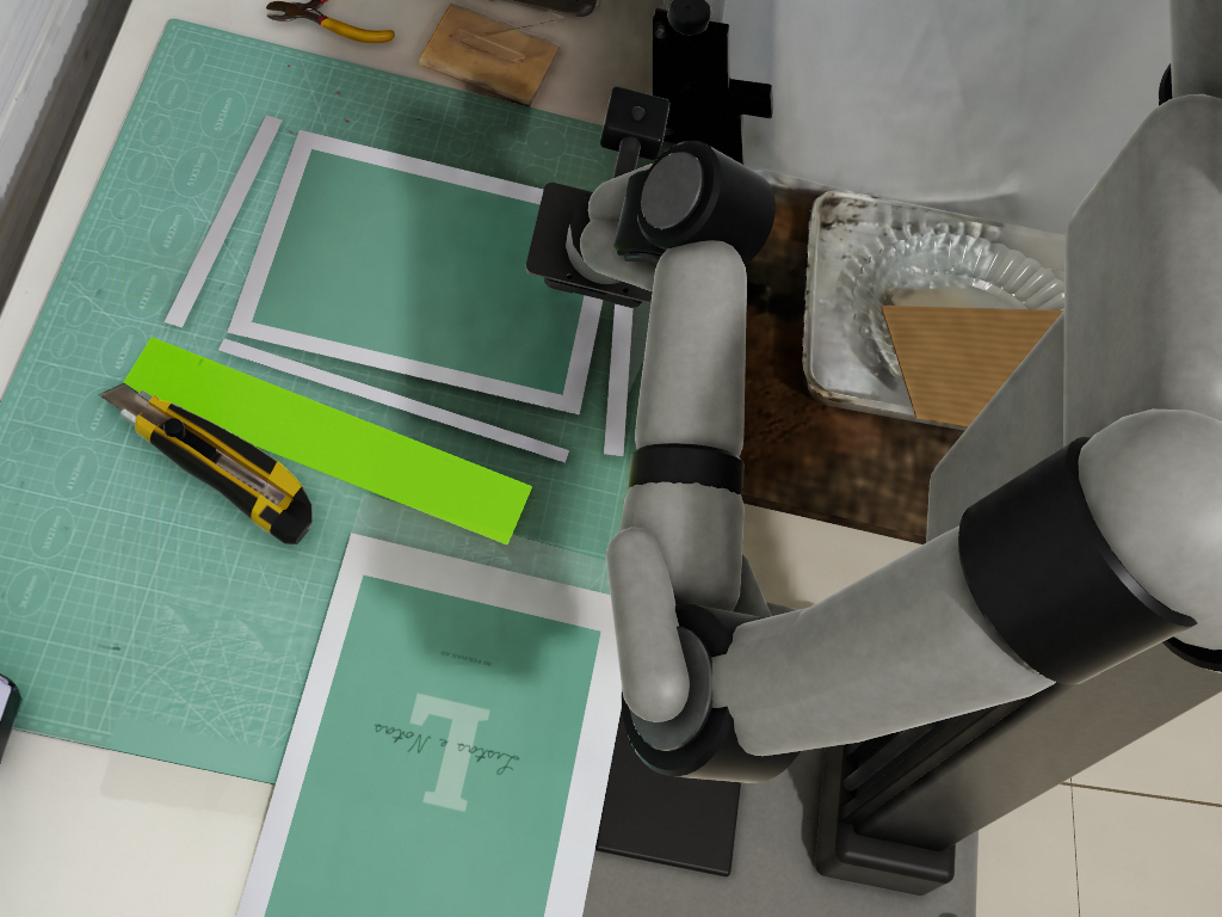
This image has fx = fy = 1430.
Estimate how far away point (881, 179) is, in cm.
188.9
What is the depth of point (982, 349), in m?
1.741
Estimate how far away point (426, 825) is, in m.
0.921
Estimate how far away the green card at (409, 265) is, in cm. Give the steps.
True size ~ 26.8 cm
Endpoints: (263, 231), (601, 310)
Size in the image = sqrt((601 - 263)**2 + (310 - 231)**2) = 347 px
Distance from the camera = focal length * true size / size in the image = 1430 * 26.8 / 347 = 110.4 cm
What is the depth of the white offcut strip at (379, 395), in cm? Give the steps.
True size ~ 26.8 cm
Endpoints: (220, 344), (566, 456)
Size in the image = sqrt((566 - 220)**2 + (456 - 344)**2) = 364 px
Distance from the camera = focal length * true size / size in the image = 1430 * 26.8 / 364 = 105.3 cm
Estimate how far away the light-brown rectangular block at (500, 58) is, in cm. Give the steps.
True size ~ 10.3 cm
Endpoints: (433, 32), (545, 76)
Size in the image = sqrt((545 - 433)**2 + (76 - 32)**2) = 120 px
Distance from the camera = focal length * true size / size in the image = 1430 * 10.3 / 120 = 122.7 cm
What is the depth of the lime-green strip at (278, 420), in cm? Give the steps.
True size ~ 30.0 cm
Endpoints: (134, 364), (520, 515)
Size in the image = sqrt((520 - 134)**2 + (515 - 364)**2) = 414 px
Distance from the camera = focal length * true size / size in the image = 1430 * 30.0 / 414 = 103.6 cm
